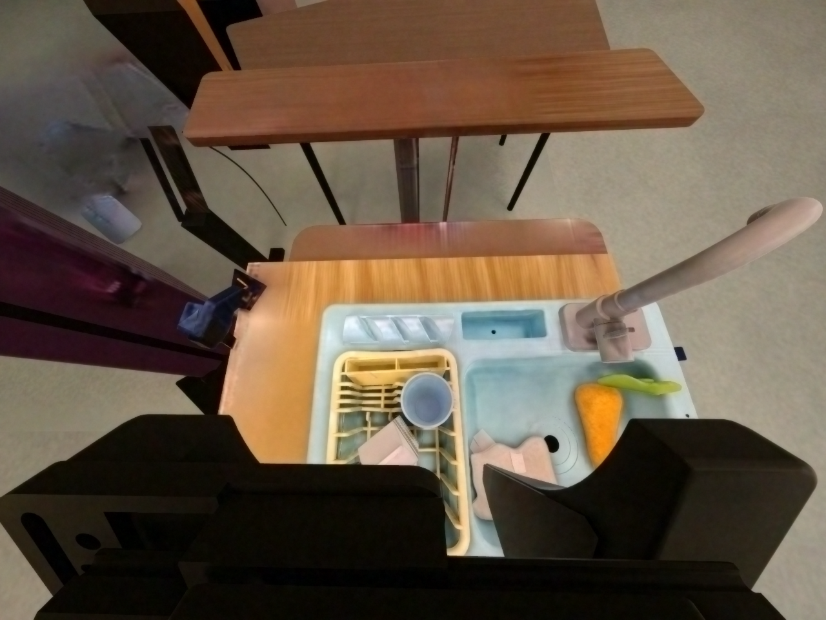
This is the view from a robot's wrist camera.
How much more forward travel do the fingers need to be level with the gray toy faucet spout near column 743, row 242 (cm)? 4.7 cm.
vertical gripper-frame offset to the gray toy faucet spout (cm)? 11.9 cm up.
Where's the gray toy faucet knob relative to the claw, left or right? Right.
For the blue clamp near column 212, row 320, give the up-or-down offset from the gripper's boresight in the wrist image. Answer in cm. 1.6 cm up.
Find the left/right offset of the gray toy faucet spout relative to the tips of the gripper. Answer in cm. 18.2 cm right.
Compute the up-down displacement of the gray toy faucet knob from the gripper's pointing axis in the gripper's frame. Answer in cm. 3.4 cm up.
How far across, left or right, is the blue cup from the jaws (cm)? 1.7 cm right.
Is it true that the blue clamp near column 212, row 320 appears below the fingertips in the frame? No.
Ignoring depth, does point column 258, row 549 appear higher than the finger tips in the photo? No.
